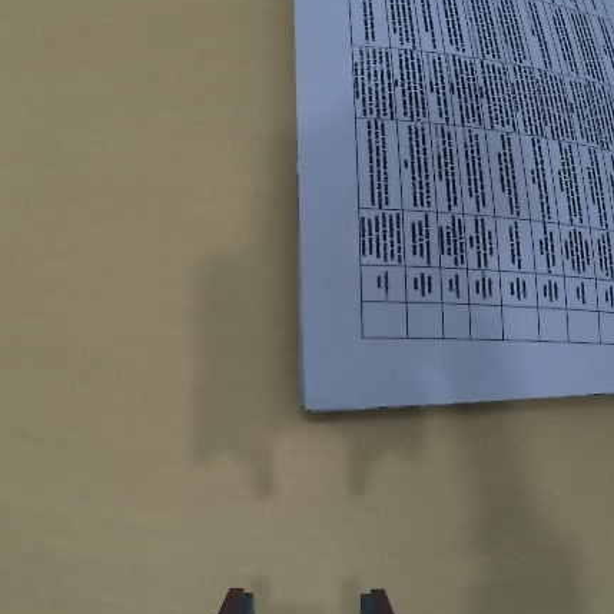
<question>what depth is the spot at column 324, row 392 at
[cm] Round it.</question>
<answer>20</answer>
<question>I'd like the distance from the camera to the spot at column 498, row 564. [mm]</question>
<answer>206</answer>
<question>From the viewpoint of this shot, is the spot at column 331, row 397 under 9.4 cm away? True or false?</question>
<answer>false</answer>
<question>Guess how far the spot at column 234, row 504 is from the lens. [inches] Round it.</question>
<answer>8</answer>
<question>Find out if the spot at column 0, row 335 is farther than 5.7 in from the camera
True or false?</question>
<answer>true</answer>
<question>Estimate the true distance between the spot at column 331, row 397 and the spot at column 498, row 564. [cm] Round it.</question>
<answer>12</answer>
